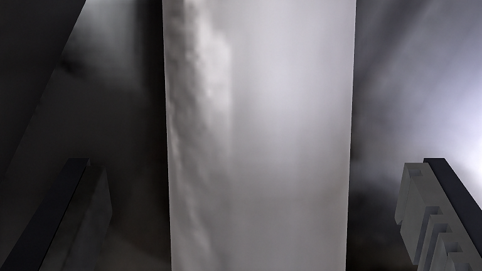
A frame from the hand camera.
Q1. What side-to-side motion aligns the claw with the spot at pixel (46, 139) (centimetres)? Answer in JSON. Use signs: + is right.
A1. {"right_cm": -4.9}

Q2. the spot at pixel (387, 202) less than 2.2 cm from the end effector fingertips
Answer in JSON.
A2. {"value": false}

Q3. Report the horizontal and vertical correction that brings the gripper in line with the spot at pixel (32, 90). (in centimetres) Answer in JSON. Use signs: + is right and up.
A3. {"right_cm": -4.9, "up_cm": 0.5}

